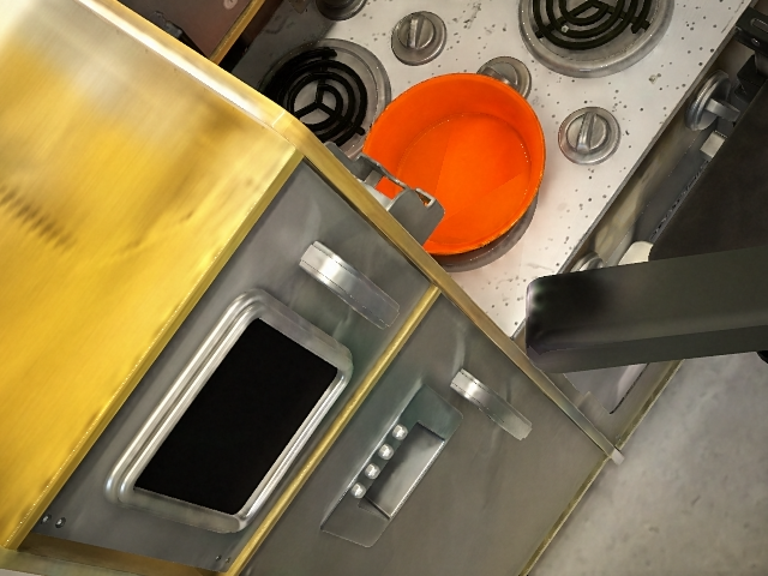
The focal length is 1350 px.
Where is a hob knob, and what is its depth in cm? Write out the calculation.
Position in the image: (585, 131)
Edge pixels: (572, 148), (602, 118)
Apparent span = sqrt((602 - 572)**2 + (148 - 118)**2) = 42 px
True span ~ 3.5 cm
Depth = focal length * true span / apparent span = 1350 * 3.5 / 42 = 112.5 cm
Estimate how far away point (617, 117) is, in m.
1.141
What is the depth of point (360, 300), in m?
0.804
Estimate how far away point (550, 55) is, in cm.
116.5
